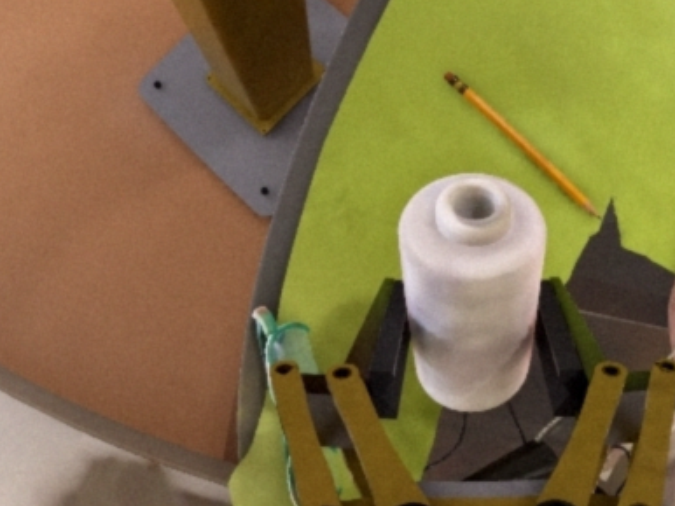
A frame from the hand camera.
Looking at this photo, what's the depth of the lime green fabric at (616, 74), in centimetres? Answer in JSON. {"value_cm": 30.9}
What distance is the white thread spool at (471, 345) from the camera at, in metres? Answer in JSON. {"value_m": 0.172}
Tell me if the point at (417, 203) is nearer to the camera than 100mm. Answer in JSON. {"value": false}
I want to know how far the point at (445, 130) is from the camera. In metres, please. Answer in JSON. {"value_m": 0.309}
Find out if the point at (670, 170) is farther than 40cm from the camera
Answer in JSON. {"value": false}
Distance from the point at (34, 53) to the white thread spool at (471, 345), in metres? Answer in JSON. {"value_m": 1.354}
